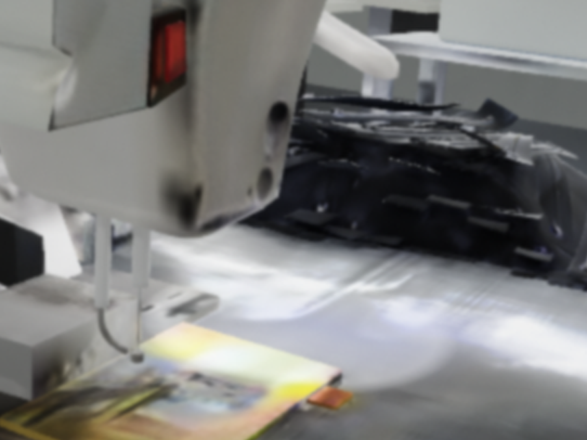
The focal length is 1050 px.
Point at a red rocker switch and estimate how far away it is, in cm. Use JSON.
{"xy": [173, 34], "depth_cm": 32.9}
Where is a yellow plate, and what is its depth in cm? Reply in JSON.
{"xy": [142, 424], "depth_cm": 41.0}
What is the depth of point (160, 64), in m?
0.328
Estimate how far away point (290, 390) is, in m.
0.454
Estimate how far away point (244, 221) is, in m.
0.708
